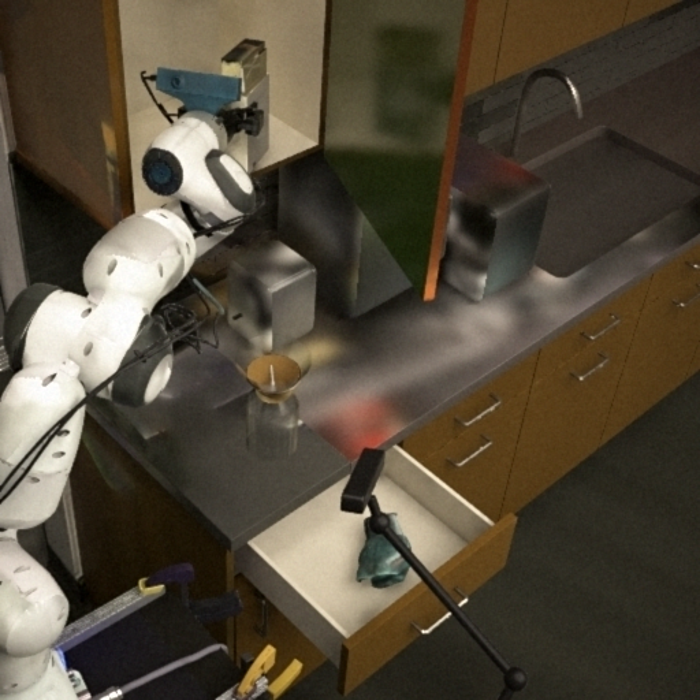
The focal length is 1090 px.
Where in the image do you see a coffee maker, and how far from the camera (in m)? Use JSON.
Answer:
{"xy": [270, 434], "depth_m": 2.089}

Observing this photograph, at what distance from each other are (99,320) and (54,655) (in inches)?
21.93

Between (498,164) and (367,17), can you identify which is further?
(498,164)

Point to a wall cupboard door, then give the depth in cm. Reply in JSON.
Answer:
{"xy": [378, 144], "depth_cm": 180.0}

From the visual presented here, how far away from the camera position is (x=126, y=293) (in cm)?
135.5

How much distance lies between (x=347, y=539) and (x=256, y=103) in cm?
90.3

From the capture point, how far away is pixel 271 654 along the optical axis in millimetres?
1658

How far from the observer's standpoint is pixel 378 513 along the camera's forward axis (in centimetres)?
158.4

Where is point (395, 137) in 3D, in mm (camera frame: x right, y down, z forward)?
(73, -337, 1725)

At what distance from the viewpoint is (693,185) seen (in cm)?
308.1

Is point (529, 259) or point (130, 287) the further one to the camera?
point (529, 259)

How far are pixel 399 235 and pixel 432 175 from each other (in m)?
0.19

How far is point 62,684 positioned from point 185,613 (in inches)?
11.29

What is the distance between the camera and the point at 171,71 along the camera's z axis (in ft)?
5.59

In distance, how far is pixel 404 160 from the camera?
1714mm

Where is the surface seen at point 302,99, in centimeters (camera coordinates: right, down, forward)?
(-8.8, -46.8, 203.1)

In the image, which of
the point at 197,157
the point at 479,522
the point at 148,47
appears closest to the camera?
the point at 197,157

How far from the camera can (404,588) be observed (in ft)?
7.06

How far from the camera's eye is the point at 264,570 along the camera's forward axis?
208.0 cm
